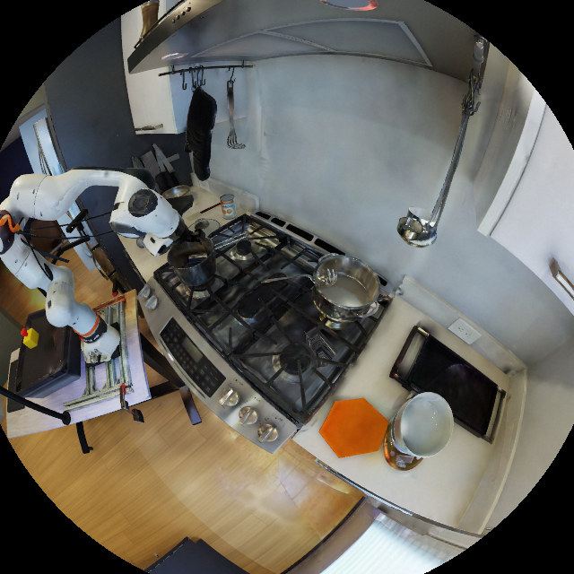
The small hanging ladle at (413, 228) appears at a camera distance of 37.7 centimeters.
In this image, the depth of the black oven mitt at (201, 113) is roughly 46.0 centimeters.
The point at (403, 223) has a depth from the camera of 38.1 centimeters.
